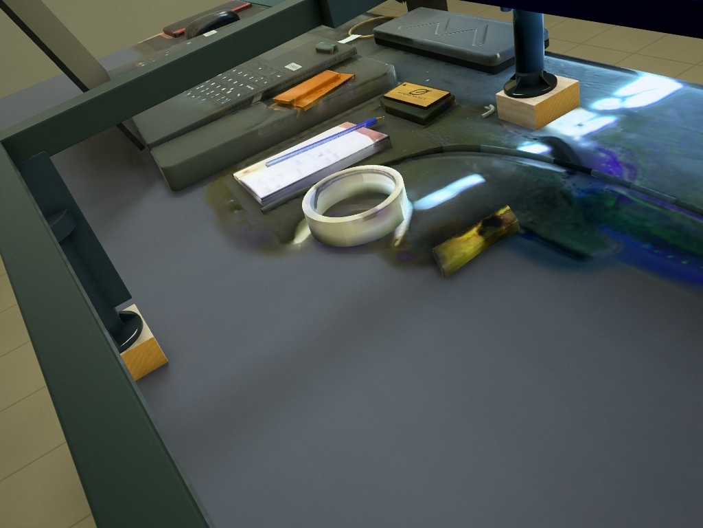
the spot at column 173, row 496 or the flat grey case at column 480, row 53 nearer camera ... the spot at column 173, row 496
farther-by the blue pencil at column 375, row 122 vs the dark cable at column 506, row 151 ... 11.1cm
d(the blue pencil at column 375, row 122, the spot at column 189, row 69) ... 29.8cm
